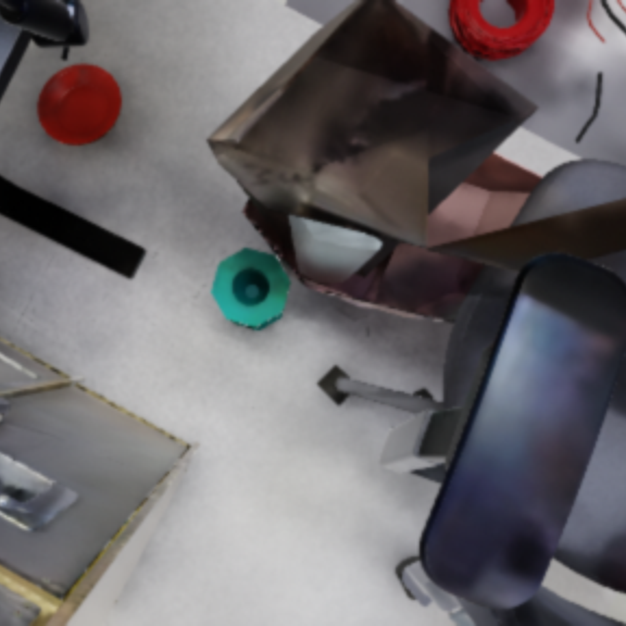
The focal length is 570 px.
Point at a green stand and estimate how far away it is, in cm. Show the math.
Position in the image: (251, 272)
Endpoints: (240, 325), (260, 252)
Apparent size = sqrt((260 - 240)**2 + (325 - 252)**2) = 76 px
Physical size ~ 12.9 cm
Distance from the camera = focal length * physical size / apparent size = 570 * 12.9 / 76 = 96.8 cm
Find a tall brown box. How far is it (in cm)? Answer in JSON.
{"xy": [359, 133], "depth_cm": 65.1}
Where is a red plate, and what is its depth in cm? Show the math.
Position in the image: (90, 90)
Endpoints: (49, 134), (110, 74)
Apparent size = sqrt((110 - 49)**2 + (134 - 74)**2) = 86 px
Physical size ~ 17.6 cm
Distance from the camera = focal length * physical size / apparent size = 570 * 17.6 / 86 = 116.7 cm
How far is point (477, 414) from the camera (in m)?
0.418
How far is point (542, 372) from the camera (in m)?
0.416
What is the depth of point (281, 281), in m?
0.968
